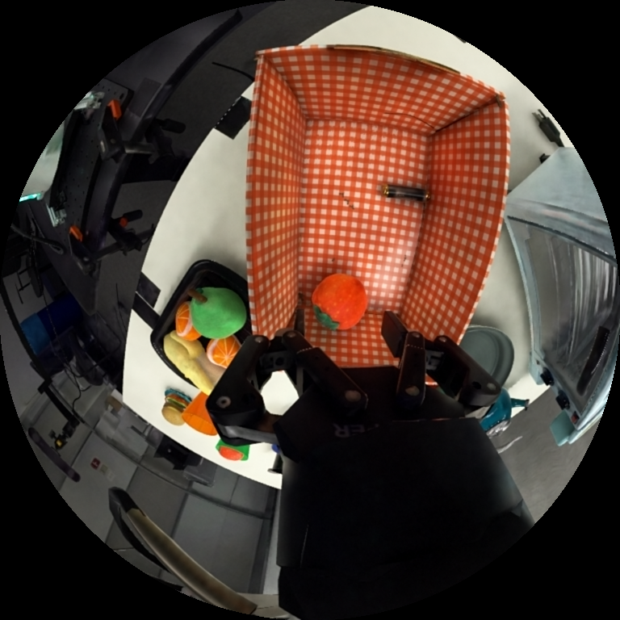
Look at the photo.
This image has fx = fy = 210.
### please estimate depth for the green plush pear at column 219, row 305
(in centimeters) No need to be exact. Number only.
20

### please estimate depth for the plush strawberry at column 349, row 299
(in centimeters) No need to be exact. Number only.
19

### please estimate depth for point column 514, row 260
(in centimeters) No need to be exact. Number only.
19

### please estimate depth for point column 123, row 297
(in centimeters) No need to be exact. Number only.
130

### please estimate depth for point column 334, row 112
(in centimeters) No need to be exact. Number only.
14

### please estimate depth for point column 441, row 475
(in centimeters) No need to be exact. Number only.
3

